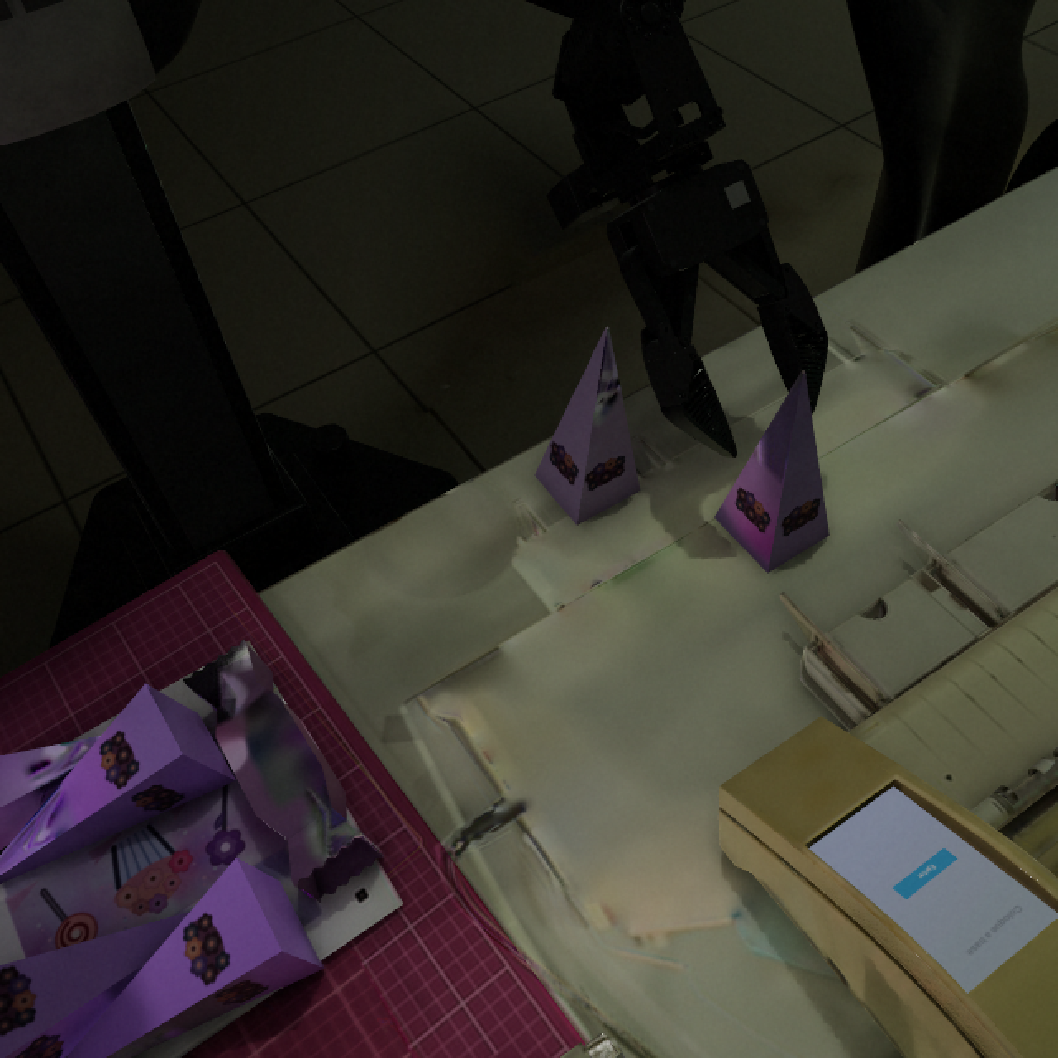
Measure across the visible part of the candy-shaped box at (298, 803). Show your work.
True size ≈ 15.6 cm
Opposite edges: (212, 661), (347, 883)
Size in pixels = √((347 − 212)² + (883 − 661)²) = 260 px
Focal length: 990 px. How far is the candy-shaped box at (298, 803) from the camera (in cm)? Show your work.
Depth = focal length × true size / size in pixels = 990 × 15.6 / 260 = 59.4 cm
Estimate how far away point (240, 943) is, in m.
0.50
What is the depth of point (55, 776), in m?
0.59
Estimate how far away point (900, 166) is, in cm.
82.6
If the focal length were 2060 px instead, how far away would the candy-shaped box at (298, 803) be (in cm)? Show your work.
Depth = focal length × true size / size in pixels = 2060 × 15.6 / 260 = 123.6 cm
